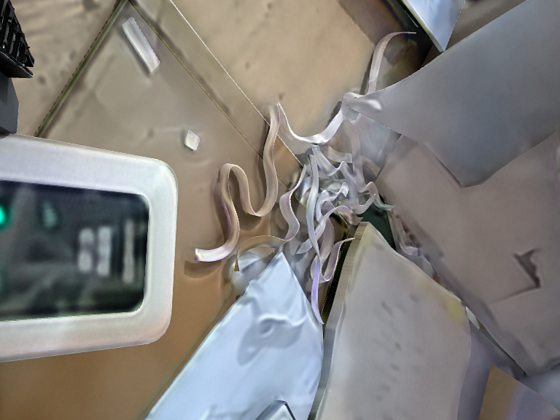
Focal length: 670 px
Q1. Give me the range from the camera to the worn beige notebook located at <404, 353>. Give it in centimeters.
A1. 46.8 centimetres.

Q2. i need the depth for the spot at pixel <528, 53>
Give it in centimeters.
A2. 42.6 centimetres or so.

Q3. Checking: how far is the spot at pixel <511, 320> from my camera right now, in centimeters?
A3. Depth: 55.6 centimetres.

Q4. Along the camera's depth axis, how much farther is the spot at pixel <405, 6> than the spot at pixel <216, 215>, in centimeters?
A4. I'd say 16.1 centimetres.

